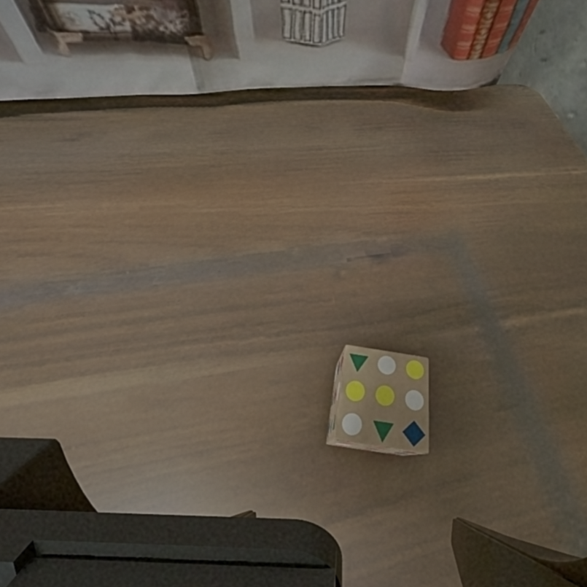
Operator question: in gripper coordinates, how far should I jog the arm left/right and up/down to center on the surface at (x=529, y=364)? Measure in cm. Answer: It's 14.9 centimeters to the right and 2.5 centimeters down in the gripper's frame.
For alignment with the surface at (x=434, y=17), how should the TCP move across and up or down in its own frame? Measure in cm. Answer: In the end effector's frame, pointing the fingers straight at the surface at (x=434, y=17) calls for a shift of 7.8 centimeters to the right and 28.7 centimeters up.
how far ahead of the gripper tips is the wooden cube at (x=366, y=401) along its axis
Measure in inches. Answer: Around 3.2 inches forward.
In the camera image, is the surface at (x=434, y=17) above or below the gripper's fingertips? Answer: The surface at (x=434, y=17) appears above the gripper's fingertips in the camera image.
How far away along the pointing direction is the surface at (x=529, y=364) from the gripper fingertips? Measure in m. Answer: Still 0.169 meters.
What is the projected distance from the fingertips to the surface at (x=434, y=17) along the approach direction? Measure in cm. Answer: 28.9 centimeters in the pointing direction.
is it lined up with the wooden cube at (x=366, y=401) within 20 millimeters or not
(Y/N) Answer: Y
